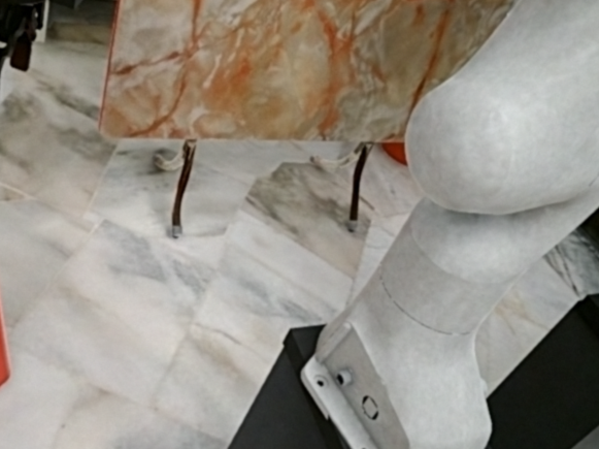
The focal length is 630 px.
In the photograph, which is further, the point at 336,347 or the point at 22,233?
the point at 22,233

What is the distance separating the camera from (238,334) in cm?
130.2

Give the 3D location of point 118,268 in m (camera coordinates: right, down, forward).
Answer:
(-0.381, 0.093, 1.306)

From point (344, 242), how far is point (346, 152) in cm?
41.1

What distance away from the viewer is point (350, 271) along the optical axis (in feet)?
5.114

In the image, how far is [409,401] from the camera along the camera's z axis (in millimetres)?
624

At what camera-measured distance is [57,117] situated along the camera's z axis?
5.192ft

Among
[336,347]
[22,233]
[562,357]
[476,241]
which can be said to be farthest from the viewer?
[22,233]

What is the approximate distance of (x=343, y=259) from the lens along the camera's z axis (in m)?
1.583

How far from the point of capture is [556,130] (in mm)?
444

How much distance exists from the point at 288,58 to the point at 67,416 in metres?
0.788

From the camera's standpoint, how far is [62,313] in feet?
3.879

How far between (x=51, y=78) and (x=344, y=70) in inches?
34.07

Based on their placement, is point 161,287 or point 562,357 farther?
point 161,287

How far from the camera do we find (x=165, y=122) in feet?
4.113

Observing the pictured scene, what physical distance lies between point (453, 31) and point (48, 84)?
1072 millimetres

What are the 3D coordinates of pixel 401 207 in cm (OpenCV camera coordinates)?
(28.5, -5.1, 183.0)

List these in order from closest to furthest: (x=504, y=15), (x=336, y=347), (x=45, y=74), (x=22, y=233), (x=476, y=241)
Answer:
(x=476, y=241) < (x=336, y=347) < (x=22, y=233) < (x=504, y=15) < (x=45, y=74)

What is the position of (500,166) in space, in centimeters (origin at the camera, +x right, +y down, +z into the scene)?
(13.4, -4.0, 44.0)

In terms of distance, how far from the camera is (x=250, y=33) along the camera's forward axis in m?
1.201

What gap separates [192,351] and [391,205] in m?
0.806

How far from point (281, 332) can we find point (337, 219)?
0.440m

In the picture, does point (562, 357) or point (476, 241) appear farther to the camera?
point (562, 357)
